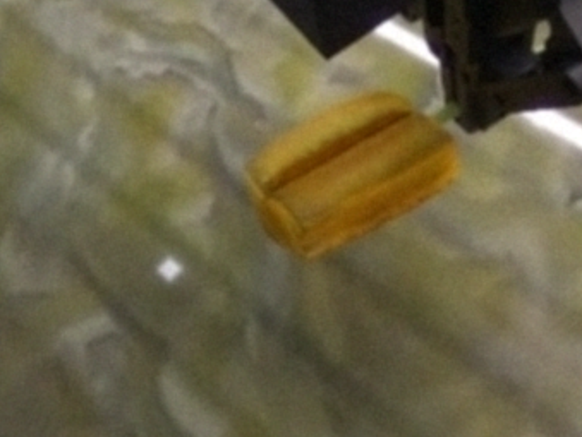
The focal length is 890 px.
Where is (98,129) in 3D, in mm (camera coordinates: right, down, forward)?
(-100, -47, 454)

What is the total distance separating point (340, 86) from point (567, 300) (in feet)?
0.492

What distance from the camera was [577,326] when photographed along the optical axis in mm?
365

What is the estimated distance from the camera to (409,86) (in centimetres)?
43.5

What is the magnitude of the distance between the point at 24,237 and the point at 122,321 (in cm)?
7.3

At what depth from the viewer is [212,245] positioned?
0.409 meters

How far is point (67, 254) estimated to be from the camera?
1.378 ft

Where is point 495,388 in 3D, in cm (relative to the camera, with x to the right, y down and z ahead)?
(8.0, 6.7, 35.8)

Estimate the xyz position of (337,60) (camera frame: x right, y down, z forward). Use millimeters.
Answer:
(23, -80, 450)

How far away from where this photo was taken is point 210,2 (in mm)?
485

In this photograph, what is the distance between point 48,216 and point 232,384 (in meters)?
0.132

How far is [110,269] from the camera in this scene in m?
0.412

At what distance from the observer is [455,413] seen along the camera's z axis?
35.5cm

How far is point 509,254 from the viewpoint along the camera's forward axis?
15.13 inches

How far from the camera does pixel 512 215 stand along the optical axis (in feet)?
1.290
